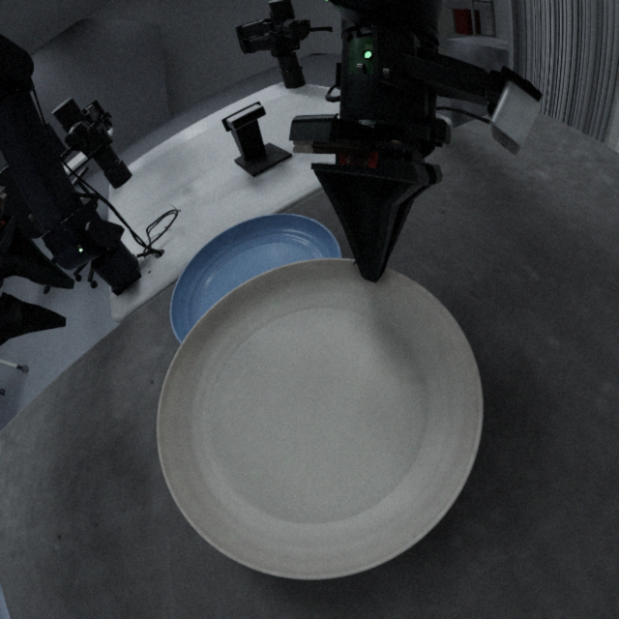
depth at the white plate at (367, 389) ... 7.0 inches
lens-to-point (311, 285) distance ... 8.8 inches
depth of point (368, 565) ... 4.1 inches
